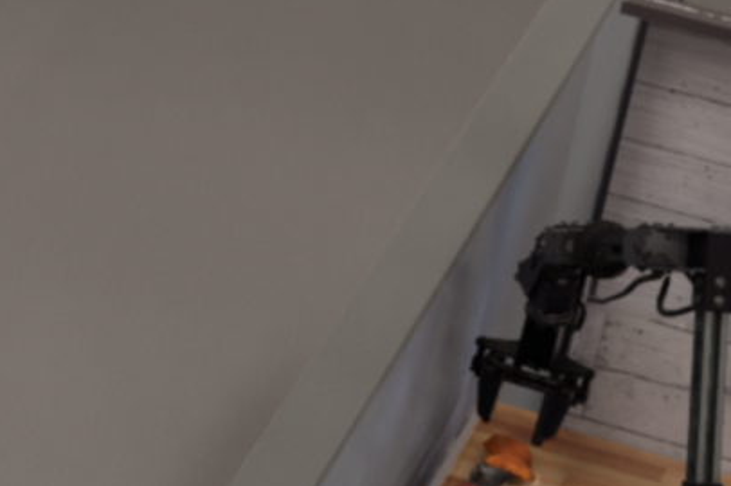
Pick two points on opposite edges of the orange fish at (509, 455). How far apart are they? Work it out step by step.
Actual size ≈ 4.6 cm
Edge pixels: (482, 443), (530, 464)
Size in the image = sqrt((530 - 482)^2 + (464 - 443)^2) = 52 px
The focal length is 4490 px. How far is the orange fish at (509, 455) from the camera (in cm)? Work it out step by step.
Distance from the camera = focal length * actual size / size in the image = 4490 * 4.6 / 52 = 397.2 cm
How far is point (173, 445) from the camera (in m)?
4.850
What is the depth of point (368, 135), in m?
5.680
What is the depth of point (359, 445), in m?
3.404
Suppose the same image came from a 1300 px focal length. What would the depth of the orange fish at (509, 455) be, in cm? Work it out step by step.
Distance from the camera = focal length * actual size / size in the image = 1300 * 4.6 / 52 = 115.0 cm
